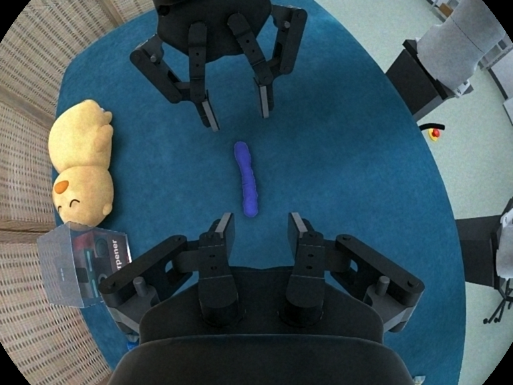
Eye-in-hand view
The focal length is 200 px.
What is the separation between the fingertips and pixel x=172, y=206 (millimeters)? Pixel x=172, y=206 sits 160 mm from the gripper's fingertips.
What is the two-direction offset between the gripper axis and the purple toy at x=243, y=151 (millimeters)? Centering the claw on the purple toy at x=243, y=151 means moving it 22 mm to the left and 50 mm up.
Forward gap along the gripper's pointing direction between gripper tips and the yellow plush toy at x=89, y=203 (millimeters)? The along-axis distance from the fingertips to the yellow plush toy at x=89, y=203 works out to 48 mm.
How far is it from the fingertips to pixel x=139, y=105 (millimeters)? Pixel x=139, y=105 lies roughly 300 mm from the fingertips.
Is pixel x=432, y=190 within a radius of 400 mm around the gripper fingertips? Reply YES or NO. YES
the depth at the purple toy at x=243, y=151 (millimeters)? In this image, the depth of the purple toy at x=243, y=151 is roughly 254 mm.
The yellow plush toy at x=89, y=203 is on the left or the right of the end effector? With the gripper as reference, the yellow plush toy at x=89, y=203 sits to the left.
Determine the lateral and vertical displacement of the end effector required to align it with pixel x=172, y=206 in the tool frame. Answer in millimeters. The in-plane displacement from the gripper axis to pixel x=172, y=206 amounts to 119 mm to the left and 20 mm down.
